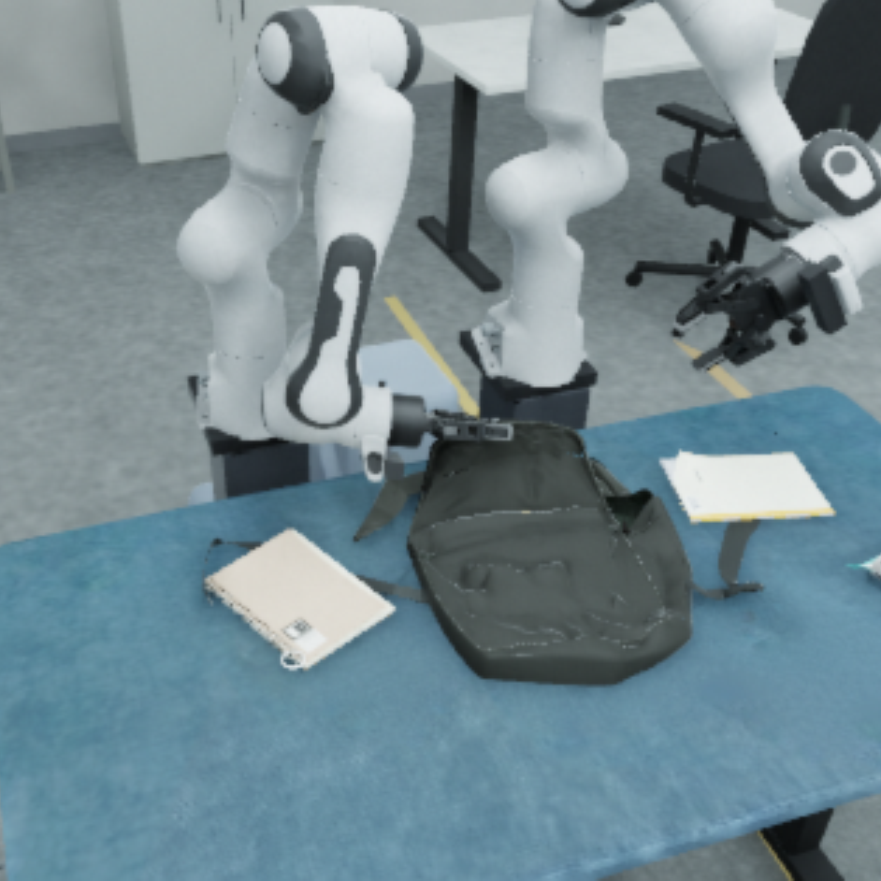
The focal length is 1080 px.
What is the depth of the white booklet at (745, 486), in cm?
159.3
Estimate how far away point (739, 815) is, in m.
1.151
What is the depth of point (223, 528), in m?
1.549
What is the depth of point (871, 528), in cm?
153.1
